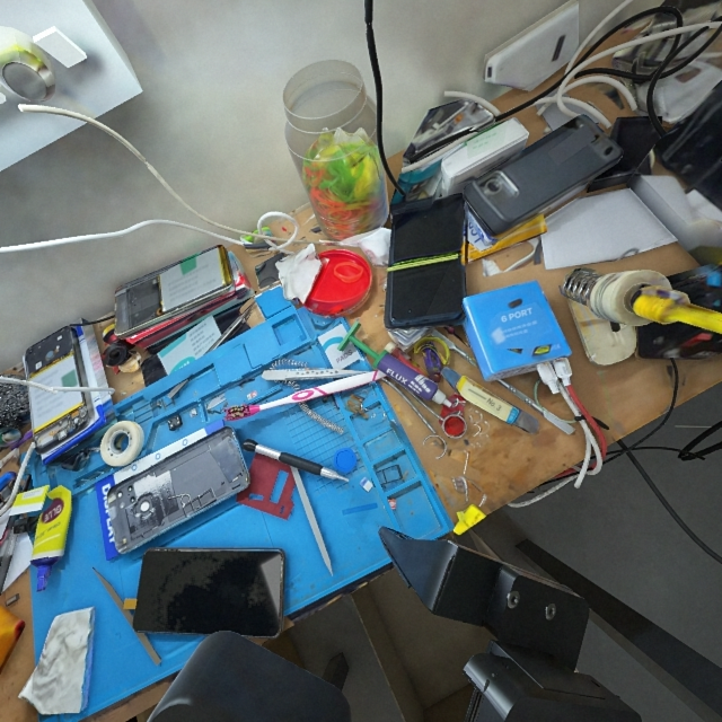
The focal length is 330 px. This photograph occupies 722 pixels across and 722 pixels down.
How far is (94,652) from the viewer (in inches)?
13.49

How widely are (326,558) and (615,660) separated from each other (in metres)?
1.02

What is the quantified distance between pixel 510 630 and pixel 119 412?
47.4cm

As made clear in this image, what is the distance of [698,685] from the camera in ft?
1.11

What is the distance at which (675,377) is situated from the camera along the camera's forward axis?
1.086 feet

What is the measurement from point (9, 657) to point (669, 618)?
4.336 ft

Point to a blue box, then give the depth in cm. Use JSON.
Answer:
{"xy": [533, 331], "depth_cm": 33.6}

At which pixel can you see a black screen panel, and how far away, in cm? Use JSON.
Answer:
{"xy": [243, 575], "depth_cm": 33.2}

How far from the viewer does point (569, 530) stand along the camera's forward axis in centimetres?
93.3

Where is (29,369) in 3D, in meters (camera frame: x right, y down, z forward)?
(-0.447, 0.011, 0.440)

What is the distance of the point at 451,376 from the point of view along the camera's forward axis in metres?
0.37

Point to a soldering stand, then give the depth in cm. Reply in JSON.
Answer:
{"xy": [660, 318], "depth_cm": 23.7}

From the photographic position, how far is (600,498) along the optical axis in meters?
0.94

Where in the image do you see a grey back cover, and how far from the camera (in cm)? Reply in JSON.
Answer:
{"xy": [526, 175], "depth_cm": 39.6}

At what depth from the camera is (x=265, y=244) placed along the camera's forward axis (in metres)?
0.46

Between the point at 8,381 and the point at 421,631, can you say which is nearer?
the point at 8,381

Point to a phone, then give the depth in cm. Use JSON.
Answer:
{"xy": [428, 236], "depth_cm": 41.1}

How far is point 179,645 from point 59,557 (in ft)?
0.58

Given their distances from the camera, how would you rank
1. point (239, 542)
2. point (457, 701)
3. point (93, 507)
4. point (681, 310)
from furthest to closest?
point (457, 701), point (93, 507), point (239, 542), point (681, 310)

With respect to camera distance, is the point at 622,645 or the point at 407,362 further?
the point at 622,645

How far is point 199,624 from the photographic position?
32.5cm

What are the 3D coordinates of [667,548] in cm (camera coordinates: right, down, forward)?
(83.2, 51.0, 88.5)
